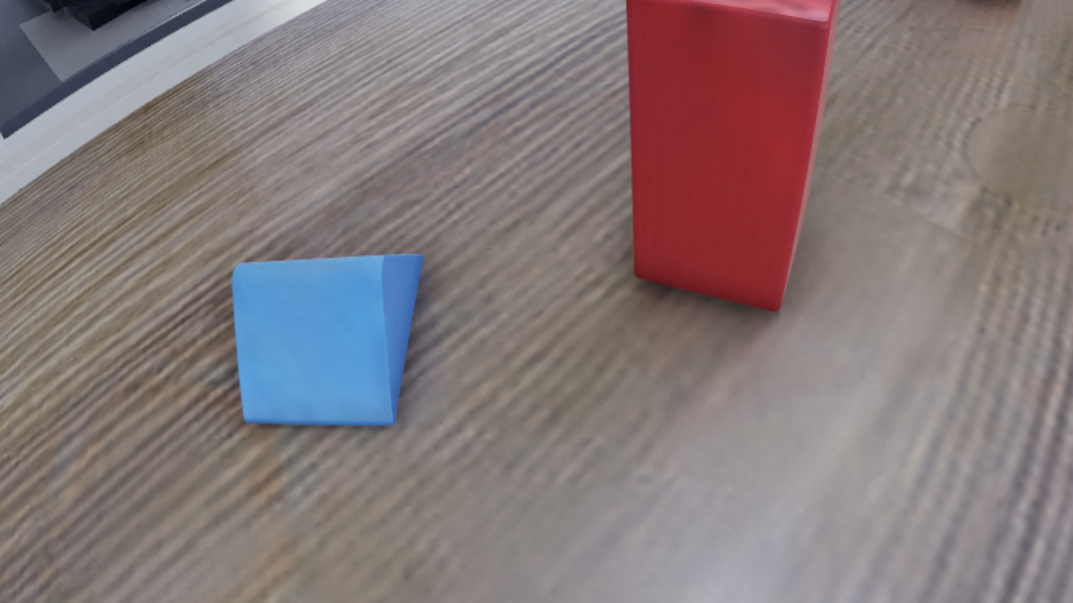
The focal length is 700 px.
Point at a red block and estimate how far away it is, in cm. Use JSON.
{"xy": [696, 92], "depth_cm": 10.0}
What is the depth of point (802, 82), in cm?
9.2
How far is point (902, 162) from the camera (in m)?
0.155
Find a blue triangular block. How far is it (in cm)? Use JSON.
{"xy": [297, 310], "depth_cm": 11.2}
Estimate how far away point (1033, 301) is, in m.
0.122
